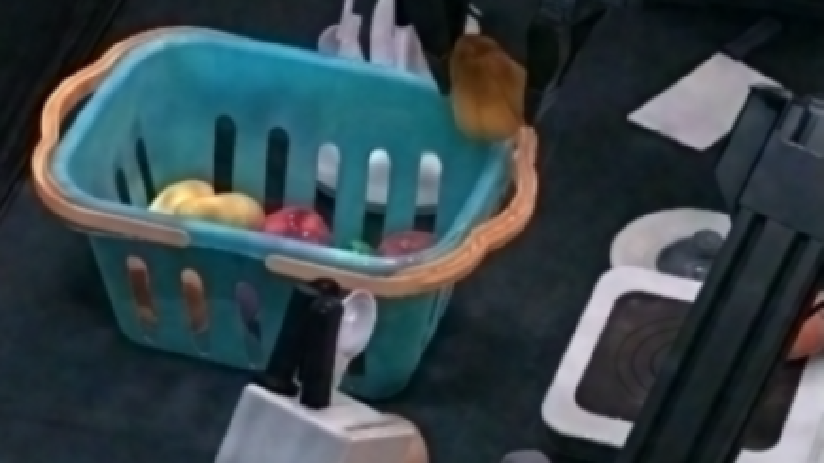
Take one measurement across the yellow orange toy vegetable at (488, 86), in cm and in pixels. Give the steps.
Physical size ≈ 5.7 cm
Edge pixels: (488, 37), (488, 139)
Size in the image = 139 − 37 = 102 px
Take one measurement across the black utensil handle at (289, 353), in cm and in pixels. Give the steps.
Physical size ≈ 5.6 cm
Edge pixels: (272, 393), (318, 291)
Size in the image = √((318 − 272)² + (393 − 291)²) = 112 px
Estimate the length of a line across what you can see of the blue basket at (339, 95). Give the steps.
Physical size ≈ 26.2 cm
Edge pixels: (34, 151), (482, 256)
Size in the image = √((482 − 34)² + (256 − 151)²) = 460 px
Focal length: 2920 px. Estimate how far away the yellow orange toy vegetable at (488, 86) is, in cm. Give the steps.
Depth = focal length × physical size / size in the image = 2920 × 5.7 / 102 = 163.2 cm
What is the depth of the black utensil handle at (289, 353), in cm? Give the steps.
Depth = focal length × physical size / size in the image = 2920 × 5.6 / 112 = 146.0 cm
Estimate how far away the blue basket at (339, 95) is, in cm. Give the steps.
Depth = focal length × physical size / size in the image = 2920 × 26.2 / 460 = 166.3 cm
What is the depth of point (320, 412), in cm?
145.8
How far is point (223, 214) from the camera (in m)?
1.697
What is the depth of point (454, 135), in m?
1.686
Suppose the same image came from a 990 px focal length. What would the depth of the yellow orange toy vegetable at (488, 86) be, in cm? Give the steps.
Depth = focal length × physical size / size in the image = 990 × 5.7 / 102 = 55.3 cm
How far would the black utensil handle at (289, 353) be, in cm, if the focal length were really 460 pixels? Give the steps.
Depth = focal length × physical size / size in the image = 460 × 5.6 / 112 = 23.0 cm
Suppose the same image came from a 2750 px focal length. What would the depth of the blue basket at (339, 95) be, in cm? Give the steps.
Depth = focal length × physical size / size in the image = 2750 × 26.2 / 460 = 156.6 cm
